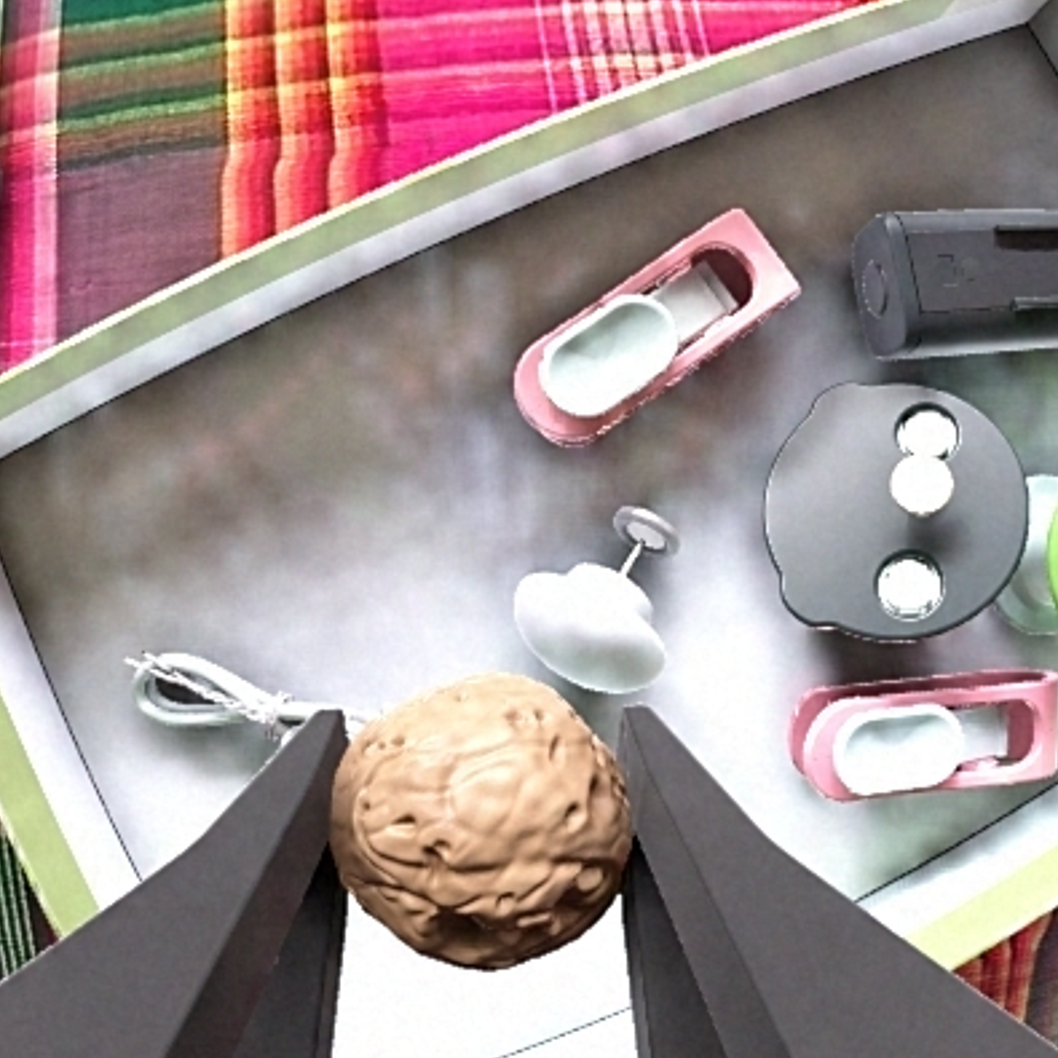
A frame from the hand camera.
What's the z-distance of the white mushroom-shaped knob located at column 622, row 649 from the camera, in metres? approximately 0.142 metres
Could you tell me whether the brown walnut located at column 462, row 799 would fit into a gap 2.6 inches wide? yes
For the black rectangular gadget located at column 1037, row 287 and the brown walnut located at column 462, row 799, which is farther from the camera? the black rectangular gadget
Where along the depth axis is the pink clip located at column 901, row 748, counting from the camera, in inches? approximately 5.8 inches
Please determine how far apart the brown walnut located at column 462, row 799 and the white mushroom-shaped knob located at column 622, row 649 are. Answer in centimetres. approximately 6.1 centimetres
